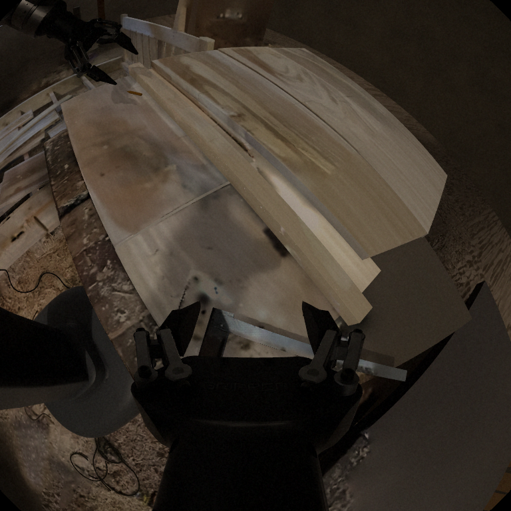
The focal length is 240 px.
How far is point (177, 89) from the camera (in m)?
0.47
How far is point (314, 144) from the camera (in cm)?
44.3
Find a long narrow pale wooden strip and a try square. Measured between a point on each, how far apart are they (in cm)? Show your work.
Long narrow pale wooden strip: pixel (300, 250), depth ≈ 32.6 cm
Try square: pixel (213, 336), depth ≈ 27.0 cm
Difference in the image plane ≈ 15.2 cm
Depth difference = 32.6 - 27.0 = 5.6 cm
Straight-line distance = √(difference in the image plane² + depth difference²) = √(15.2² + 5.6²) = 16.2 cm
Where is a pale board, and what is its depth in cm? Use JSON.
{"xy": [297, 73], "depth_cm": 59.6}
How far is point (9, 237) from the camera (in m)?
0.72
